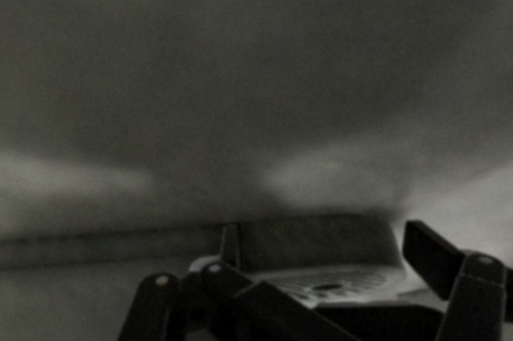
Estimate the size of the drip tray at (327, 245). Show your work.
Actual size ≈ 9.0 cm
Opposite edges: (244, 243), (397, 241)
Size in the image = sqrt((397 - 244)^2 + (243 - 241)^2) = 153 px
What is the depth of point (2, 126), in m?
0.10
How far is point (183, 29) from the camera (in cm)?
7.3
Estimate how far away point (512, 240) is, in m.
0.23
